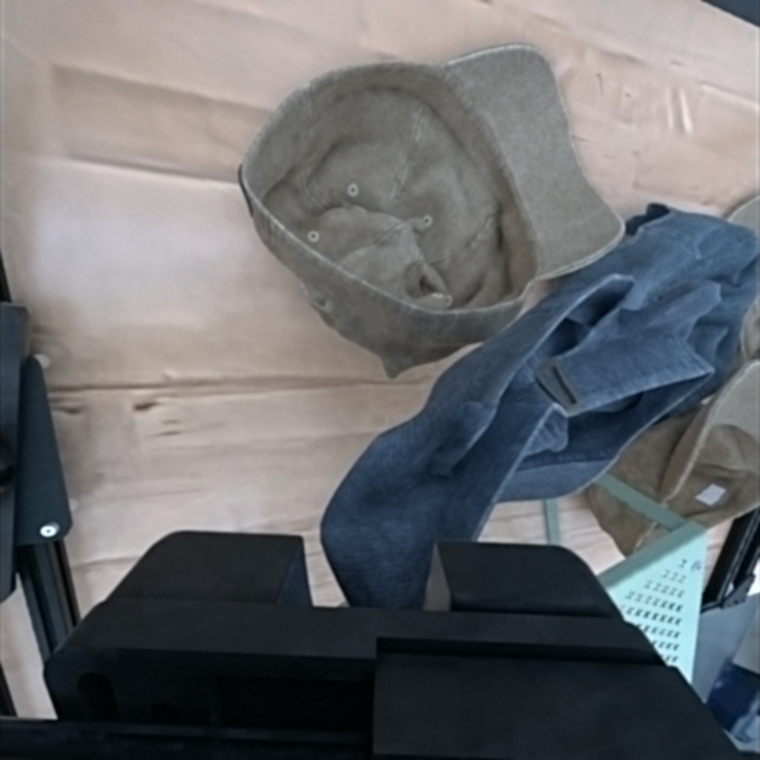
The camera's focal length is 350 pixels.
How far does the tan cap located at (421, 266) lie from the point of view of this shot in cm? Don't use digits.
twenty-three centimetres
Before grasping the tan cap located at (421, 266), what lateral and vertical alignment move is needed in cm? Don't use digits.
right by three centimetres, up by thirteen centimetres
how far sideways is the green perforated shelf located at (686, 534) from the tool tip
Measure in cm. Don't use digits.
right by twenty-two centimetres
How far back from the lens is the green perforated shelf located at (686, 534) in cm? Don't use digits.
twenty-five centimetres
